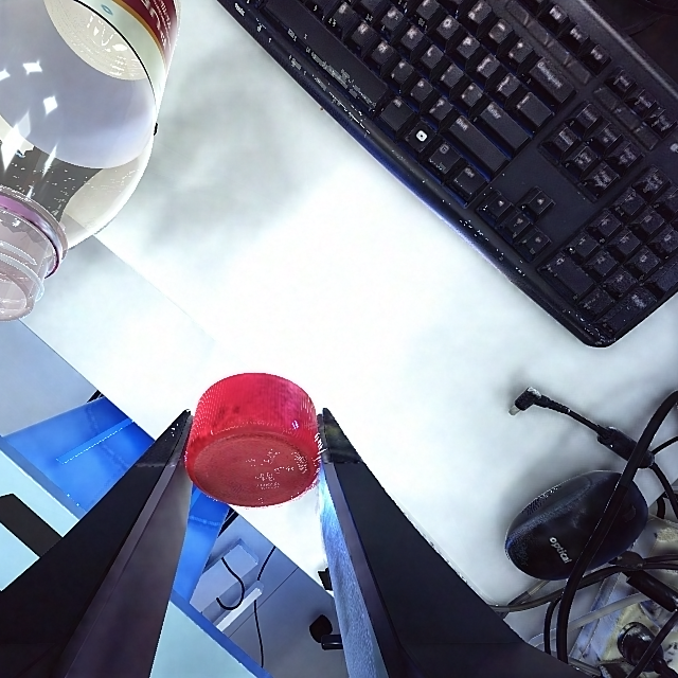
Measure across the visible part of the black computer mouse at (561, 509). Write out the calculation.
Actual span ≈ 9.0 cm
Edges: (526, 574), (582, 473)
Apparent span = √((582 − 526)² + (574 − 473)²) = 115 px
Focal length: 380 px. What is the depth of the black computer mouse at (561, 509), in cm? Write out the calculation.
Depth = focal length × actual span ÷ apparent span = 380 × 9.0 ÷ 115 = 29.7 cm
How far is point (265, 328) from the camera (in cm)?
31.5
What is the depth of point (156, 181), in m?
0.310
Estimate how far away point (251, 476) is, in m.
0.088
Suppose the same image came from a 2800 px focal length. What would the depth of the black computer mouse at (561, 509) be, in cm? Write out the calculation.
Depth = focal length × actual span ÷ apparent span = 2800 × 9.0 ÷ 115 = 219.1 cm
